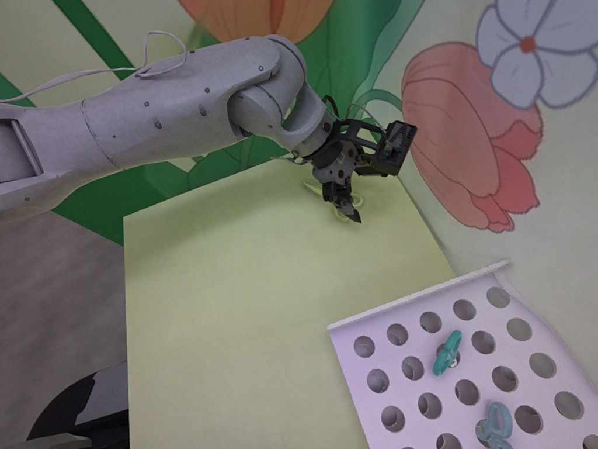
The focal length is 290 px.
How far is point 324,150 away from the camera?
1.298 feet

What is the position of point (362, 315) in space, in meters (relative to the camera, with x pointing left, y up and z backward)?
(-0.076, -0.109, -0.342)

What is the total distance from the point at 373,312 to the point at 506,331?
15.5 cm

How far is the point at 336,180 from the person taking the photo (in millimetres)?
426

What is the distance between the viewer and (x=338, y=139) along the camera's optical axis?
38.4cm

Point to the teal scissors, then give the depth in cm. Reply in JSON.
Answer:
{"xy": [447, 358], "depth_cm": 30.7}

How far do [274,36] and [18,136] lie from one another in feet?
0.954

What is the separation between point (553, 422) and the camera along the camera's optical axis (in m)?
0.295

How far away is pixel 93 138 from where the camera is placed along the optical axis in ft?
0.972

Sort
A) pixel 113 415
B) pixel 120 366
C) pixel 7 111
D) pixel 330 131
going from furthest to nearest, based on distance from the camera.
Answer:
pixel 120 366
pixel 113 415
pixel 330 131
pixel 7 111

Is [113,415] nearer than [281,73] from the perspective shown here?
No

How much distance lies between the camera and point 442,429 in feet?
1.013

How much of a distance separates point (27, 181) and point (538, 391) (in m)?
0.569

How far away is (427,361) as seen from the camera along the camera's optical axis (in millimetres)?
337

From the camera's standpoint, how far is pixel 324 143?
39.5cm

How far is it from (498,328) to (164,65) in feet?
1.563

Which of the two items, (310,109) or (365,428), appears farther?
(310,109)

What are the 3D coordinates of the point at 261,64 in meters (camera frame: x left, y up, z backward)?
(0.039, 0.170, -0.304)
